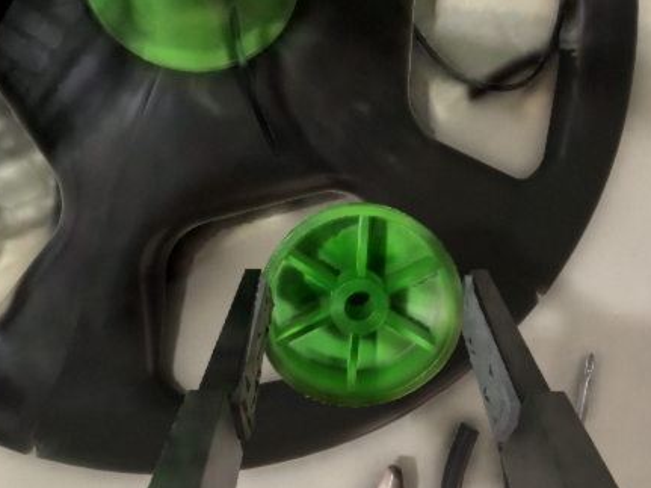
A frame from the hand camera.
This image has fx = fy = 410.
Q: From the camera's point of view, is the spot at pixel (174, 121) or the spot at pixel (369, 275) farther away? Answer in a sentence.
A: The spot at pixel (174, 121) is more distant.
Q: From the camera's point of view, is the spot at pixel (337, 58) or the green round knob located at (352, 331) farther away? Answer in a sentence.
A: The spot at pixel (337, 58) is more distant.
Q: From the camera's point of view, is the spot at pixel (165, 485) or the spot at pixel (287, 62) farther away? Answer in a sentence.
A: The spot at pixel (287, 62) is more distant.
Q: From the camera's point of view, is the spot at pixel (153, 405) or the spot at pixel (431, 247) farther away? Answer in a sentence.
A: The spot at pixel (153, 405) is more distant.
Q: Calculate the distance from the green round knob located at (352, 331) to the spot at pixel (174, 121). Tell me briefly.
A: Estimated: 13.3 cm.
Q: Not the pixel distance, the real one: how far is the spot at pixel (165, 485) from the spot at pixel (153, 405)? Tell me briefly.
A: About 17.8 cm.
